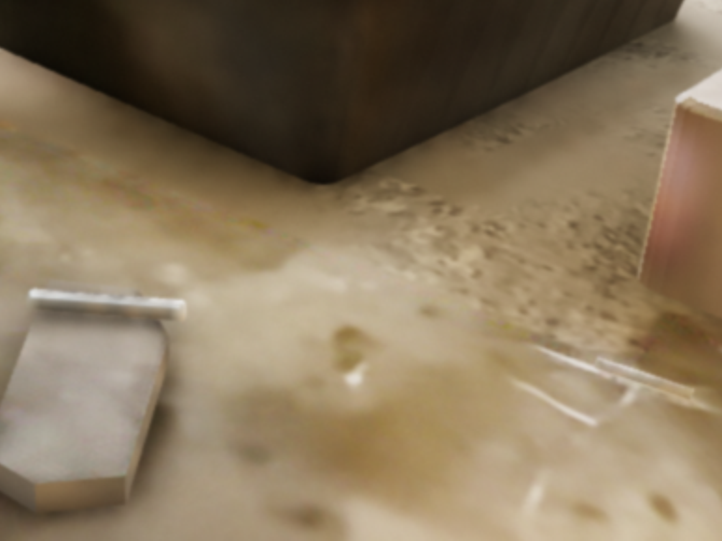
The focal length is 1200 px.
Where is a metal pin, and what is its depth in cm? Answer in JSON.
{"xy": [47, 303], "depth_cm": 40.6}
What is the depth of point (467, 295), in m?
0.458
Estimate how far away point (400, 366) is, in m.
0.414
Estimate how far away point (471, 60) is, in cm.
57.8
